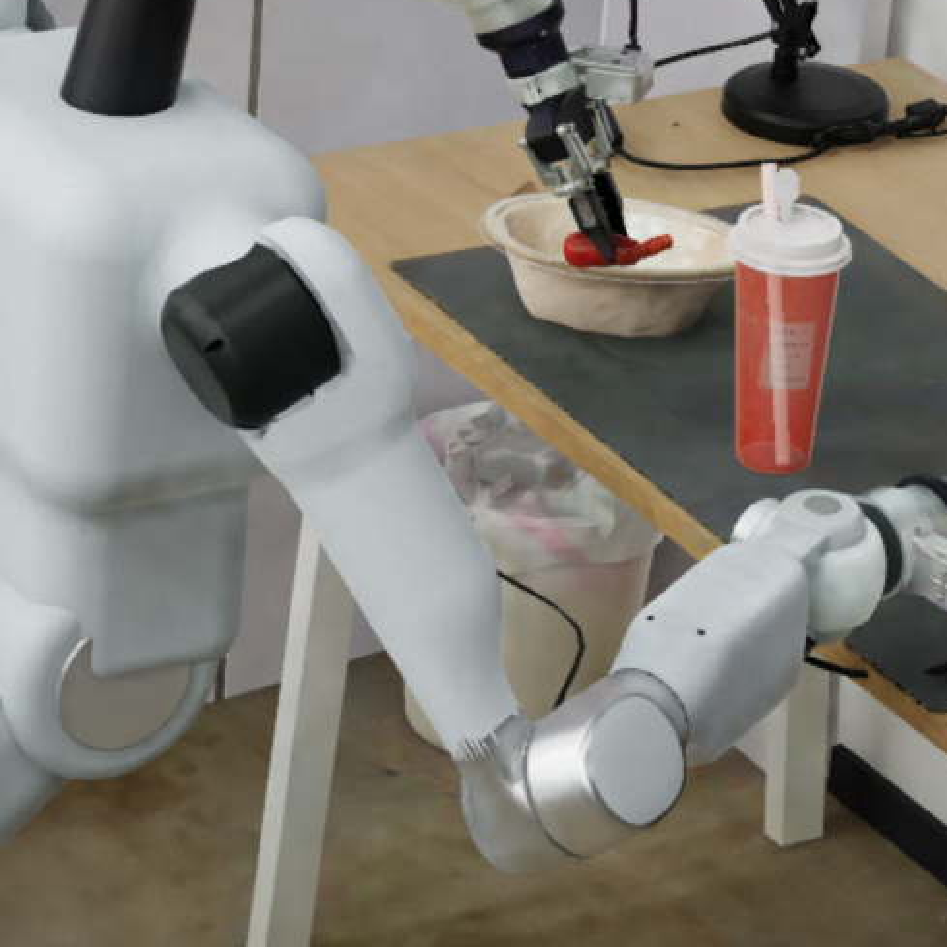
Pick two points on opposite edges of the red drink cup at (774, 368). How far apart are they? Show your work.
True size ≈ 6.4 cm
Opposite edges: (736, 365), (822, 373)
Size in pixels = √((822 - 736)² + (373 - 365)²) = 86 px
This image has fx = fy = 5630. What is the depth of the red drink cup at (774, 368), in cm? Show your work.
Depth = focal length · true size / size in pixels = 5630 · 6.4 / 86 = 419.0 cm
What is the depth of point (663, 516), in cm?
412.8
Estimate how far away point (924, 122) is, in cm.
479.4
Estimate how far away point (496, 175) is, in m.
4.653
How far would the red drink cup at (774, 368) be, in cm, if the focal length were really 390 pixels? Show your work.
Depth = focal length · true size / size in pixels = 390 · 6.4 / 86 = 29.0 cm
